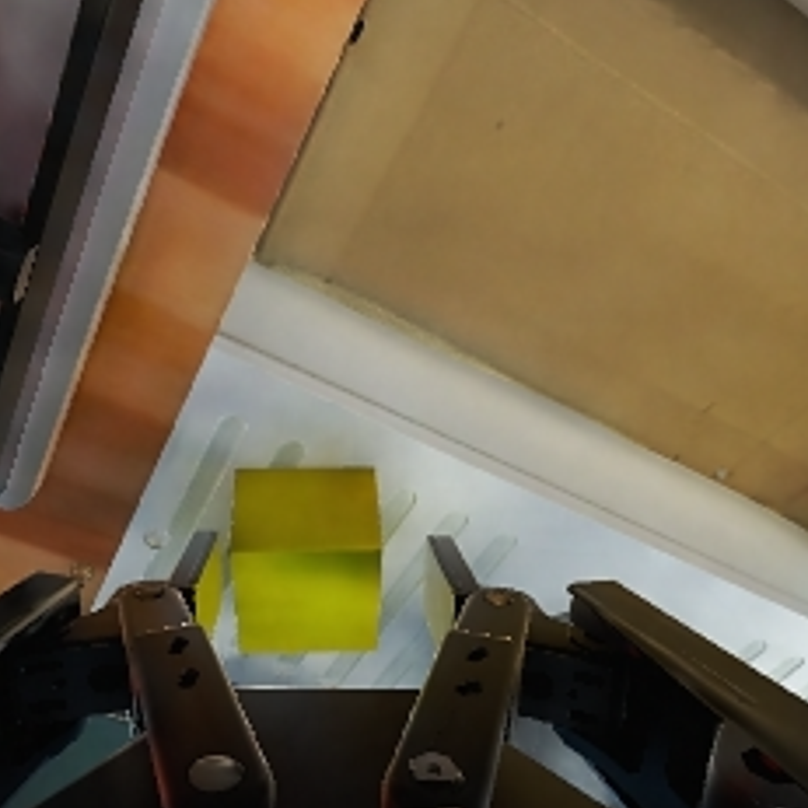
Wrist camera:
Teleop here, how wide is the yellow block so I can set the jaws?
0.040 metres.

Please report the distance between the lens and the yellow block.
0.171 metres.

